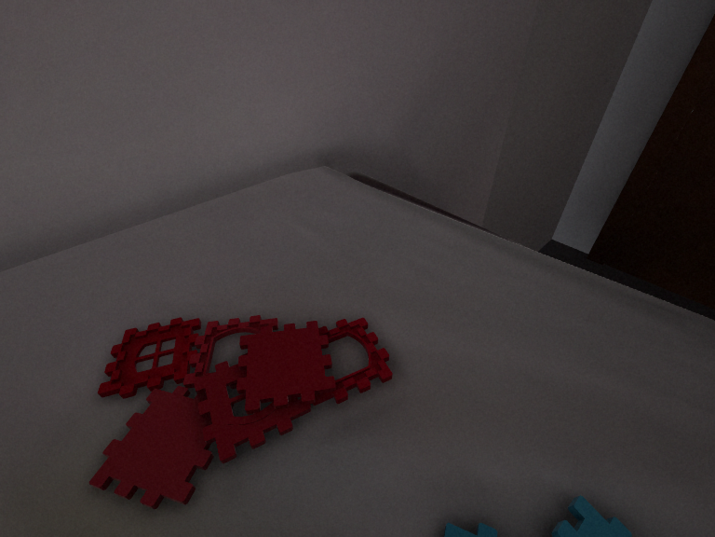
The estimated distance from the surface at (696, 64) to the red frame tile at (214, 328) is 59.9 inches.
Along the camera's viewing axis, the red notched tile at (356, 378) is 7.5 inches out.
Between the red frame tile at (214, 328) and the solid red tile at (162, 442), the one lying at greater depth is the red frame tile.
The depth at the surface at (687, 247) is 47.3 inches.
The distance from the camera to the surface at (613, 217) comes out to 52.3 inches.
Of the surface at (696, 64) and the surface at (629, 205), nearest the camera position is the surface at (696, 64).
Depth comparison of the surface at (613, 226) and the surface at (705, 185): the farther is the surface at (613, 226).
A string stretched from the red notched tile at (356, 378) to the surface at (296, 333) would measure 1.8 inches.
